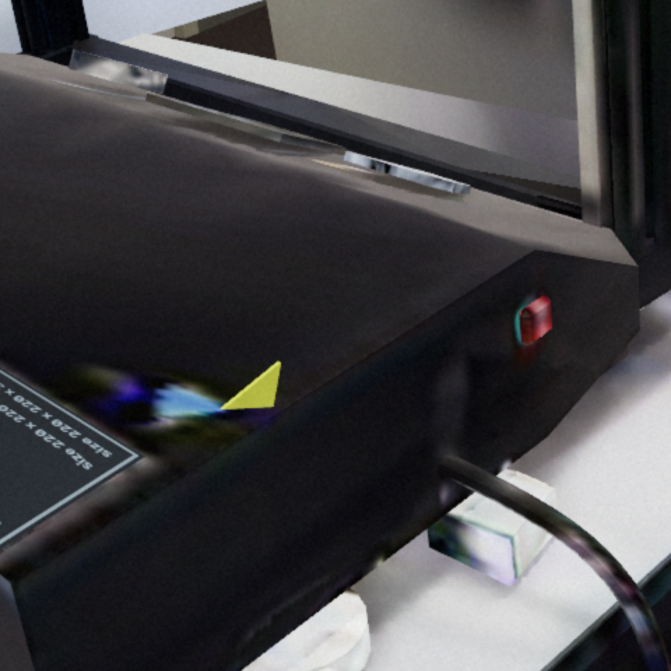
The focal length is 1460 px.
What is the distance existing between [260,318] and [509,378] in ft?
0.23

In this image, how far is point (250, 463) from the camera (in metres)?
0.32

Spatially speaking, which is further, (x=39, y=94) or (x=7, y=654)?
(x=39, y=94)

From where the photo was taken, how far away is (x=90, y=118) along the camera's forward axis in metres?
0.51

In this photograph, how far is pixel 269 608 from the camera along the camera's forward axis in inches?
13.37

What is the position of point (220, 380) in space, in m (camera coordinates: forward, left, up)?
(0.338, 0.027, -0.011)

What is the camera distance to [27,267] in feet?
1.33

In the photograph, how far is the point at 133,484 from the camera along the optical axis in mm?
306

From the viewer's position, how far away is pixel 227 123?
49.3 cm

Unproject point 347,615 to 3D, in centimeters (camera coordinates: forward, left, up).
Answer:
(36.7, -0.3, -7.0)

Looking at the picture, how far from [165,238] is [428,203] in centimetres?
7.9

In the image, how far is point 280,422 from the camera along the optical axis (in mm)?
325

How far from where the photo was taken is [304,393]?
32.9 centimetres

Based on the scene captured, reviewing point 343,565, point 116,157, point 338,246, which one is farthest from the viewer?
point 116,157

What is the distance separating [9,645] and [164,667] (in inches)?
1.47

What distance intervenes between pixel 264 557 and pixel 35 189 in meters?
0.17

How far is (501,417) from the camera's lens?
0.39 metres

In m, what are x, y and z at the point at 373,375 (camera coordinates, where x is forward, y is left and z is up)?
(0.344, -0.009, -0.009)

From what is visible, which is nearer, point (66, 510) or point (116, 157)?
point (66, 510)

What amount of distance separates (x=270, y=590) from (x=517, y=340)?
0.10 meters

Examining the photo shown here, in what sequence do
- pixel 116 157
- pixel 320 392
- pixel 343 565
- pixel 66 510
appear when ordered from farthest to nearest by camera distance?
pixel 116 157, pixel 343 565, pixel 320 392, pixel 66 510

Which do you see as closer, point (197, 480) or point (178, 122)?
point (197, 480)

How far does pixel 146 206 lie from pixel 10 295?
0.194ft
